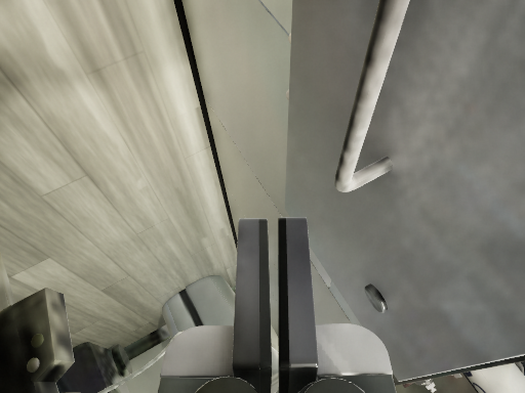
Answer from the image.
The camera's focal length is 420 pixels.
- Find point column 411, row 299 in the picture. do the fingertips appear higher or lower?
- The fingertips are higher in the picture.
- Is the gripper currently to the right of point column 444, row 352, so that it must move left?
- no
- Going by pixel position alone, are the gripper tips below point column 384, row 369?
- No.
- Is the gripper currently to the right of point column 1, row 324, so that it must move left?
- yes
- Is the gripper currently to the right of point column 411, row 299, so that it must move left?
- no
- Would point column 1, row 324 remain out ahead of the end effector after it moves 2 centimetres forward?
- no
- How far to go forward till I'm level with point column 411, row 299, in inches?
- 2.3 inches or so.
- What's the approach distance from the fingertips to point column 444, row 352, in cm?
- 3.8 centimetres or so.
